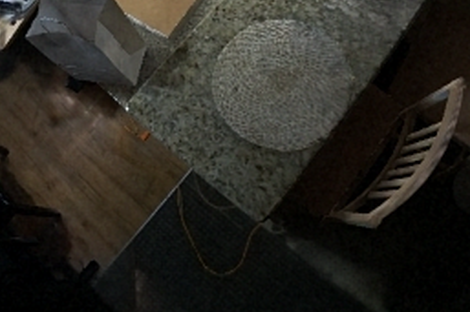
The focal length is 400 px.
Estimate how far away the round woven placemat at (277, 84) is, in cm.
109.3
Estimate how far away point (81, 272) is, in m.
1.860
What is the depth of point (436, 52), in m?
1.387
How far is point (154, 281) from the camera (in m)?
1.855
